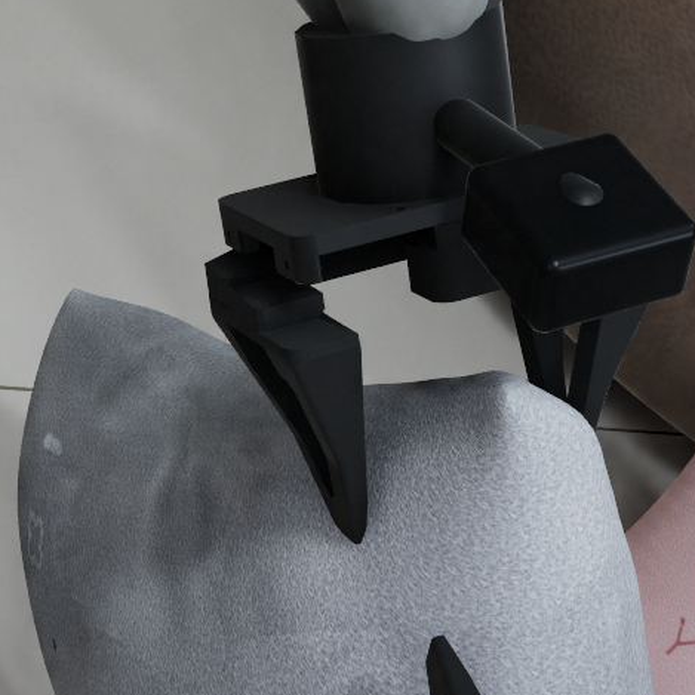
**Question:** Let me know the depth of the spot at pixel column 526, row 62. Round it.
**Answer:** 0.98m

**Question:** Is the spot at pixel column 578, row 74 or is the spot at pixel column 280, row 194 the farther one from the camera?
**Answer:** the spot at pixel column 578, row 74

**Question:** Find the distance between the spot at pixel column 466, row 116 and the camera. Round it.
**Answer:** 0.47m

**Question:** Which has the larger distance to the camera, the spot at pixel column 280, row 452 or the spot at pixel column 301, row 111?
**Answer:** the spot at pixel column 301, row 111

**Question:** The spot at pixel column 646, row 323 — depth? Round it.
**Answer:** 1.06m

